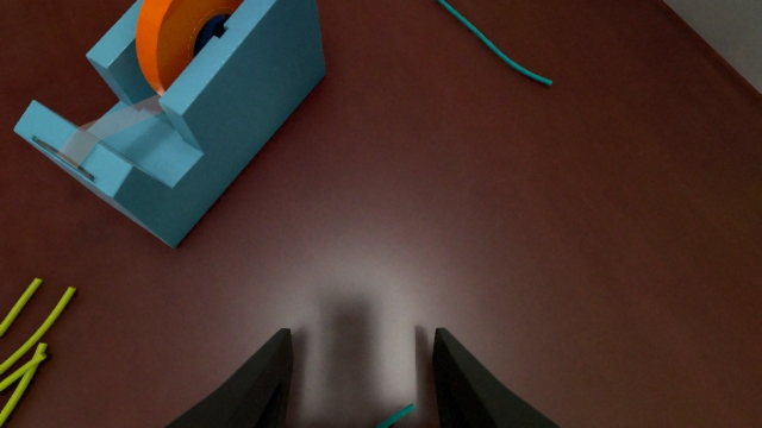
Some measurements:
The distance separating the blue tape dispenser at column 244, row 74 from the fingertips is 105 millimetres.
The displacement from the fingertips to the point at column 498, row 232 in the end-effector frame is 62 millimetres right, 5 millimetres up and 62 millimetres forward.
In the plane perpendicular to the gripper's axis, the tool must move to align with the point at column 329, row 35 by 19 millimetres left and 90 millimetres up.
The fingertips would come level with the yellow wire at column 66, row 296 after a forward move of 36 millimetres.
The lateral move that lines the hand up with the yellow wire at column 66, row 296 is 118 millimetres left.
